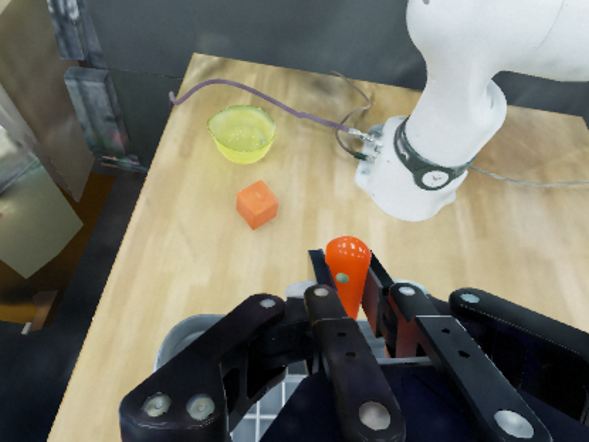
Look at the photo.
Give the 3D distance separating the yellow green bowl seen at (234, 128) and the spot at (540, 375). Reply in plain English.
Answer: The segment joining the yellow green bowl seen at (234, 128) and the spot at (540, 375) has a length of 65.4cm.
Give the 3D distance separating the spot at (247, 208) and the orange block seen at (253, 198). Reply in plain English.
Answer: The segment joining the spot at (247, 208) and the orange block seen at (253, 198) has a length of 1.9cm.
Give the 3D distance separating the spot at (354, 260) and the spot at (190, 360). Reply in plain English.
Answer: The segment joining the spot at (354, 260) and the spot at (190, 360) has a length of 7.6cm.
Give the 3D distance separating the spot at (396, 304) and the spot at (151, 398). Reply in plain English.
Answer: The segment joining the spot at (396, 304) and the spot at (151, 398) has a length of 7.7cm.
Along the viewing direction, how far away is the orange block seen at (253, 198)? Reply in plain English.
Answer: Measured from the camera, the orange block seen at (253, 198) is 57.7cm away.
